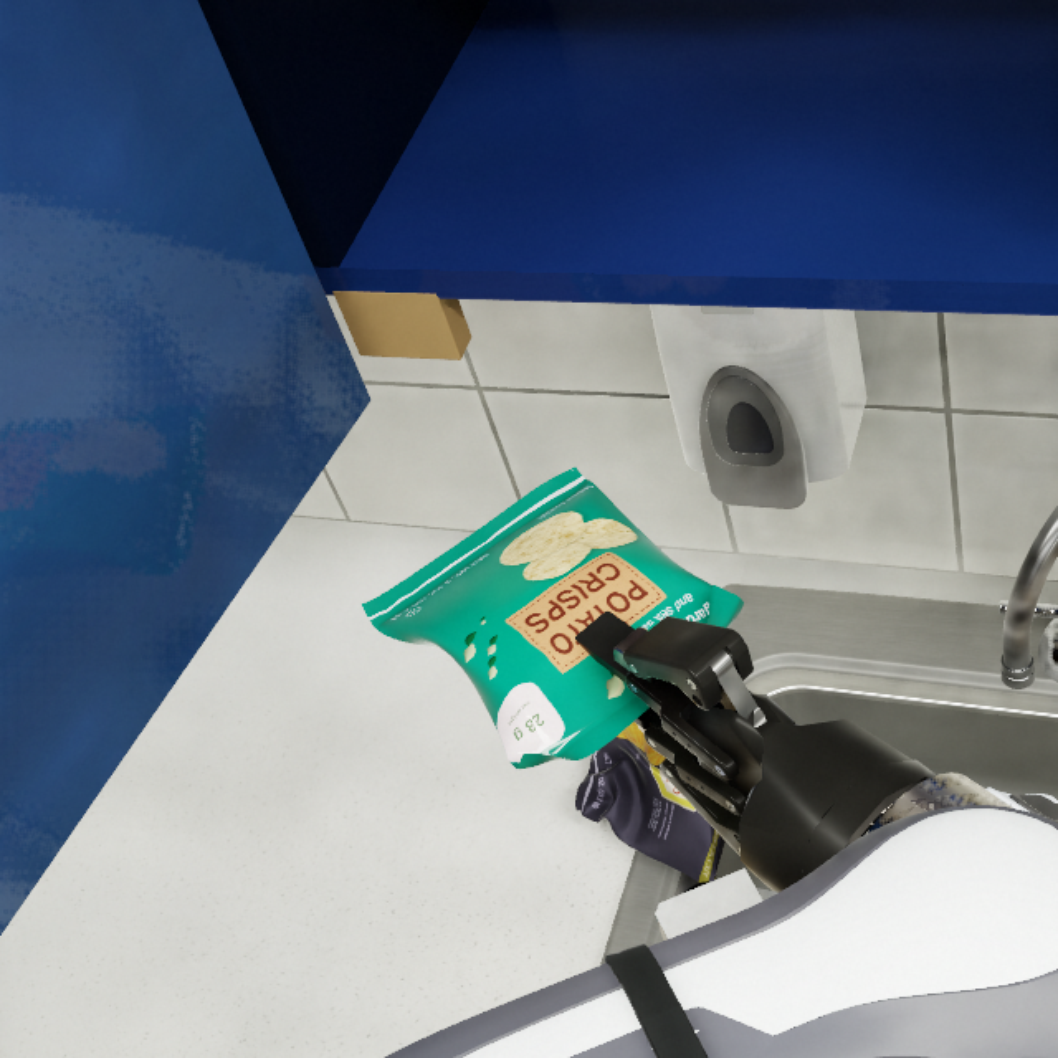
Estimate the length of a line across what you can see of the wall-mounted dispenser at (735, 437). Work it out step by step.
Real size ≈ 7.6 cm
Endpoints: (699, 437), (799, 437)
Apparent size = 799 − 699 = 100 px
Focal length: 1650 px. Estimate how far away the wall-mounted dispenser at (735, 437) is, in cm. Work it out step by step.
Distance = focal length × real size ÷ apparent size = 1650 × 7.6 ÷ 100 = 125.4 cm
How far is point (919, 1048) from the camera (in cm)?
43.0
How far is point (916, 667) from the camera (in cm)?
138.1
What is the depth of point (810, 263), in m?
0.773
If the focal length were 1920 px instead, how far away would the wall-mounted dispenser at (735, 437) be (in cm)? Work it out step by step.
Distance = focal length × real size ÷ apparent size = 1920 × 7.6 ÷ 100 = 145.9 cm
